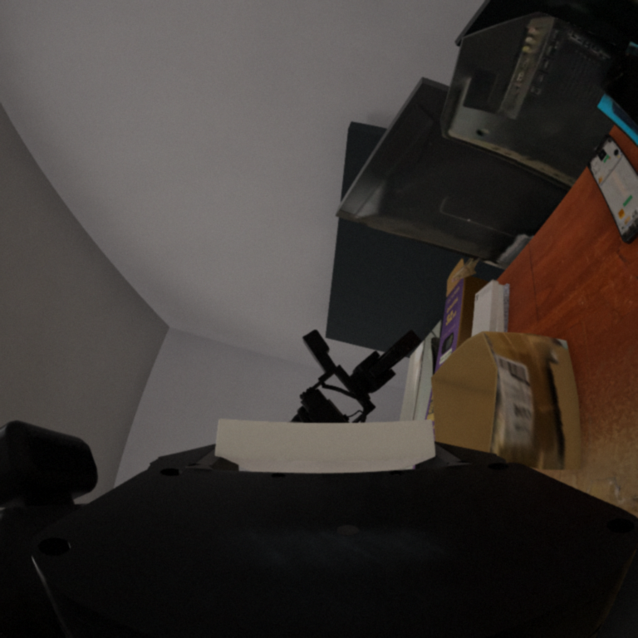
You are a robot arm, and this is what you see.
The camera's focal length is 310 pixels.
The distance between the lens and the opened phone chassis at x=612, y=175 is 0.237 meters.
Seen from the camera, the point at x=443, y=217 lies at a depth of 0.537 meters.
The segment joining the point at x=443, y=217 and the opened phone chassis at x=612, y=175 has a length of 0.330 meters.
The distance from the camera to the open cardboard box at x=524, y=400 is 0.266 meters.
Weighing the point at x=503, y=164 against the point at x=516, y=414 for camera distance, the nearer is the point at x=516, y=414.
